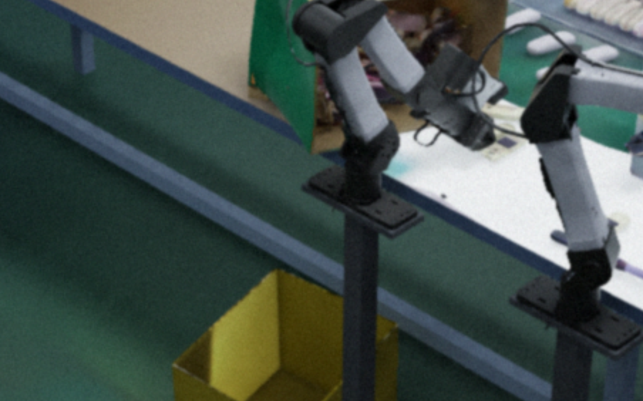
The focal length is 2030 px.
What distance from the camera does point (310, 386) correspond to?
423.8cm

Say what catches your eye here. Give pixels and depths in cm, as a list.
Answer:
- yellow open box (255,397): 420.7 cm

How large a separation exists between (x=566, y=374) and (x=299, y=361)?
3.600ft

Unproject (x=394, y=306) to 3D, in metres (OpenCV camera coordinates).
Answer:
(0.149, 0.215, 4.143)

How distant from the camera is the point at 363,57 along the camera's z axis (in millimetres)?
3719

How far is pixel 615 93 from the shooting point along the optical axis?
292.4 cm

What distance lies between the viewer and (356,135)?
3.363m

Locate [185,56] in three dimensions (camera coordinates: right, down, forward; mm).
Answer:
(-258, -274, 3861)

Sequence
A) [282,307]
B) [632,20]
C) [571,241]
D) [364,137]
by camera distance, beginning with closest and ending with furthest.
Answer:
[571,241] < [364,137] < [632,20] < [282,307]

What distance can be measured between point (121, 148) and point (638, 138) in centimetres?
155.8

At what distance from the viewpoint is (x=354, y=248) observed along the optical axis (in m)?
3.486

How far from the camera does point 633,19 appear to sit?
3935 mm

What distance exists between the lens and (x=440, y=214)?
3.465 meters

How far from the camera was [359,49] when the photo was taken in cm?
369.5

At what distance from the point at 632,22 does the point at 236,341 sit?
1003 millimetres

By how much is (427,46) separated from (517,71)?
18.4 cm

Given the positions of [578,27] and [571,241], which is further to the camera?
[578,27]

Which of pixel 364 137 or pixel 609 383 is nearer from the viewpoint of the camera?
pixel 364 137
